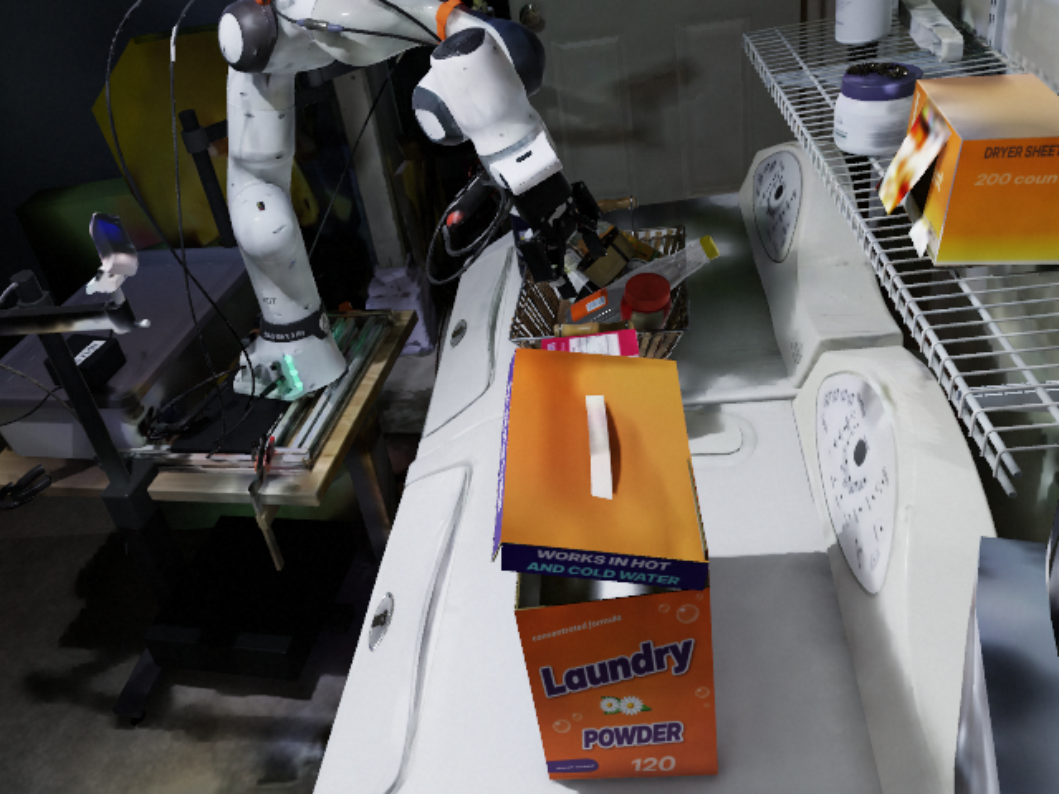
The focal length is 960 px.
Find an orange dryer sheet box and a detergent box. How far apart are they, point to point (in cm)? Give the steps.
Orange dryer sheet box: pixel (987, 141), depth: about 82.9 cm
Detergent box: pixel (616, 493), depth: about 78.3 cm
Difference in the image plane: about 44.4 cm
Depth difference = 82.9 - 78.3 = 4.6 cm
Straight-line distance = sqrt(difference in the image plane^2 + depth difference^2) = sqrt(44.4^2 + 4.6^2) = 44.6 cm
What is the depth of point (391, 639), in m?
1.152
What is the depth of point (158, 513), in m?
2.289
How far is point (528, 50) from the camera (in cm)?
119.3
